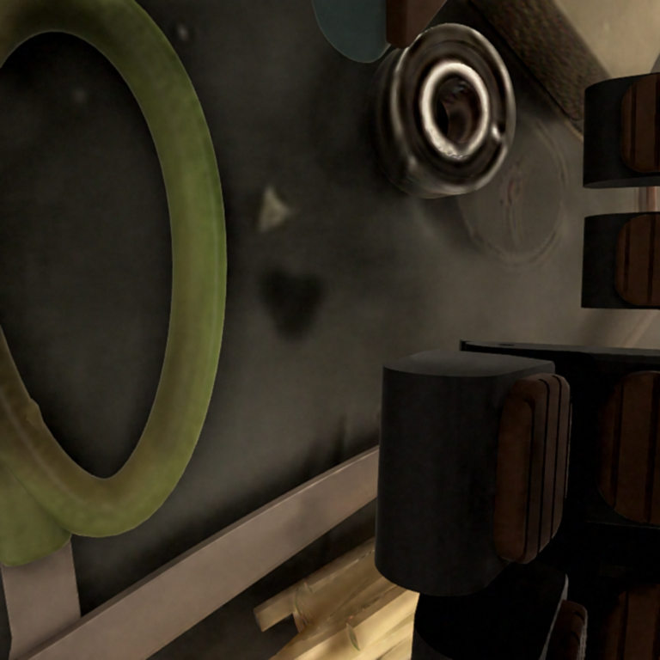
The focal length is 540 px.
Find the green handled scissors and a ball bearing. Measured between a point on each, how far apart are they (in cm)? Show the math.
Green handled scissors: at (51, 497), depth: about 8.0 cm
Ball bearing: at (441, 57), depth: about 10.9 cm
Offset in the image plane: about 10.2 cm
Depth offset = 10.9 - 8.0 = 2.9 cm
Total distance = sqrt(offset in the image plane^2 + depth offset^2) = sqrt(10.2^2 + 2.9^2) = 10.6 cm
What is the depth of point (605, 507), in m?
0.066
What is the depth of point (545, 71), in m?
0.131
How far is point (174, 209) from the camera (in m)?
0.088
